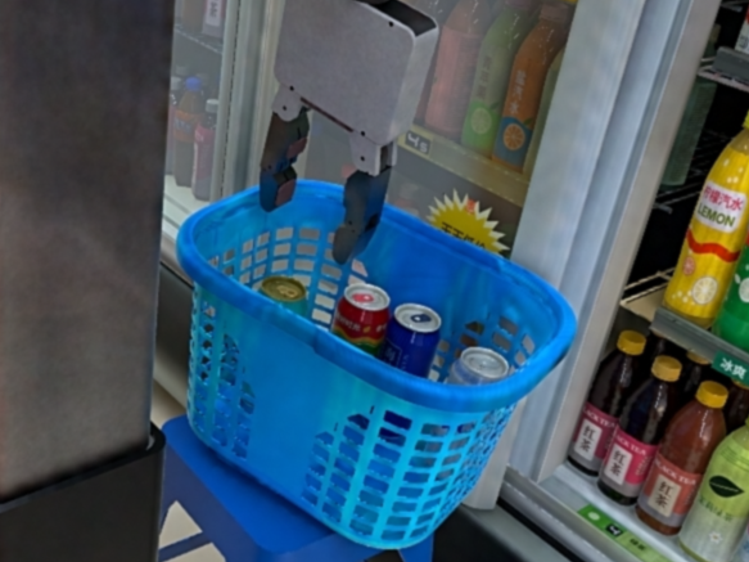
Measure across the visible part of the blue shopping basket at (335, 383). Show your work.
True size ≈ 40.1 cm
Edge pixels: (176, 241), (497, 441)
Size in the image = √((497 − 176)² + (441 − 241)²) = 378 px
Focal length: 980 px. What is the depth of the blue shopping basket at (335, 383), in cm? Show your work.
Depth = focal length × true size ÷ size in the image = 980 × 40.1 ÷ 378 = 104.0 cm
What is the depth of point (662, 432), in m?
1.17
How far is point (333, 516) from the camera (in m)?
1.09
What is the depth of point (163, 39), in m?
0.52
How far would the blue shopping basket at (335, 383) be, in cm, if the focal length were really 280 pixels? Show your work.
Depth = focal length × true size ÷ size in the image = 280 × 40.1 ÷ 378 = 29.7 cm
